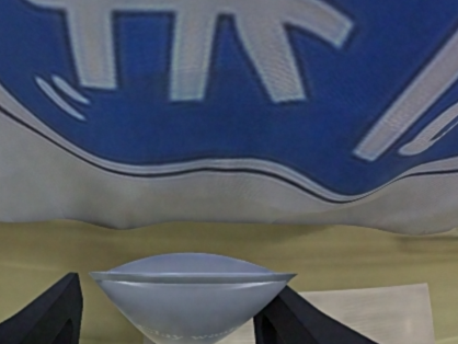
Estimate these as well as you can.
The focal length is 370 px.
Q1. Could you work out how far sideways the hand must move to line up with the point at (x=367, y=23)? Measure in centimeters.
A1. 7.5 cm right, roughly.

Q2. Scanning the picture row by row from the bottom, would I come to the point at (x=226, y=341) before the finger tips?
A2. Yes.

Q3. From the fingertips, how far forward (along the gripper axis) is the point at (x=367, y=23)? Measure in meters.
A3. Roughly 0.044 m.

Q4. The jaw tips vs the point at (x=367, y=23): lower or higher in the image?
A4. In the image, the jaw tips appear lower than the point at (x=367, y=23).

